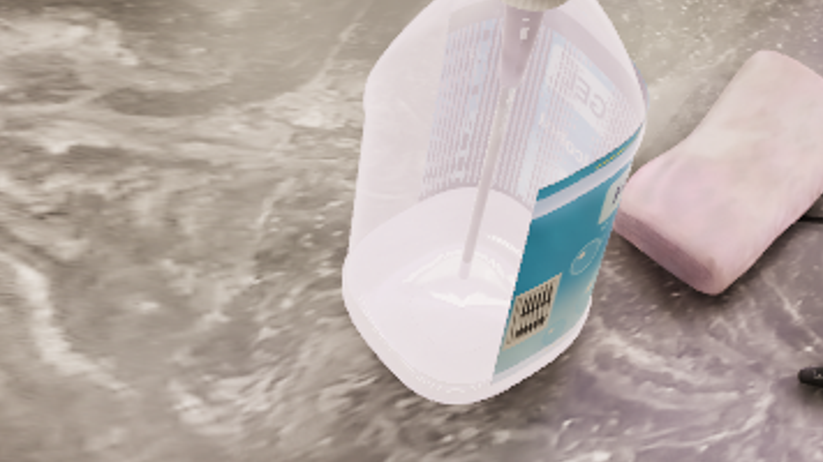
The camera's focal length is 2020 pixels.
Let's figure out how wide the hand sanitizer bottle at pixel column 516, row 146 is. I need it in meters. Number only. 0.119
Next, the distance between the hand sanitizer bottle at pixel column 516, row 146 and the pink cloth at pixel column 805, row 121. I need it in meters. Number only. 0.298
